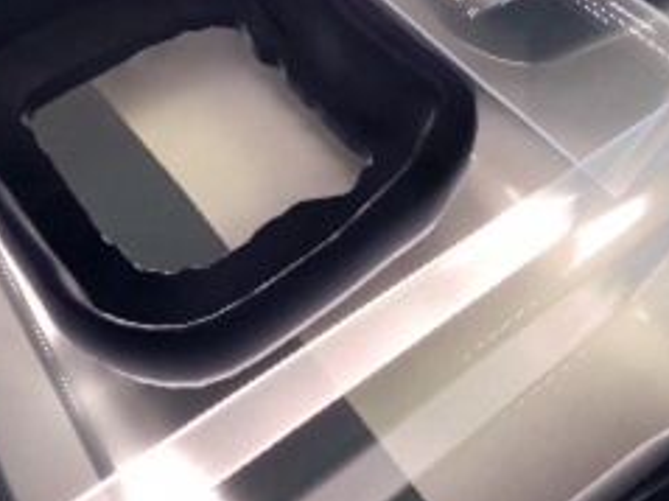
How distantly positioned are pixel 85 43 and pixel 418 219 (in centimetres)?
4.7

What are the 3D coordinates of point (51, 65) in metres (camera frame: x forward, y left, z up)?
(0.073, 0.033, 0.022)

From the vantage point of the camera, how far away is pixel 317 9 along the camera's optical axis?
6.9 cm

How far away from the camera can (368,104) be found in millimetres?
69

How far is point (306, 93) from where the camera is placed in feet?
0.242

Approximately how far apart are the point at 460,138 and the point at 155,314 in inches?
1.27

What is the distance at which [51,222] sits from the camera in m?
0.063

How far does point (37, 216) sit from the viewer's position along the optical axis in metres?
0.063

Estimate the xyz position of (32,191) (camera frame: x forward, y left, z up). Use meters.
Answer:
(0.064, 0.031, 0.006)

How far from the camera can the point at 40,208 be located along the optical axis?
0.063 meters

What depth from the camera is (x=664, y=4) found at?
0.080 metres

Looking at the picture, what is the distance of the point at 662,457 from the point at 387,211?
2.7cm

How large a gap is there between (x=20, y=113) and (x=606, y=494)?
0.067 meters

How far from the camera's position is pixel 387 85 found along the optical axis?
6.5cm

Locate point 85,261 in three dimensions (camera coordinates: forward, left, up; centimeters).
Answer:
(6.1, 2.4, -0.1)

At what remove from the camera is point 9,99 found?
0.231ft
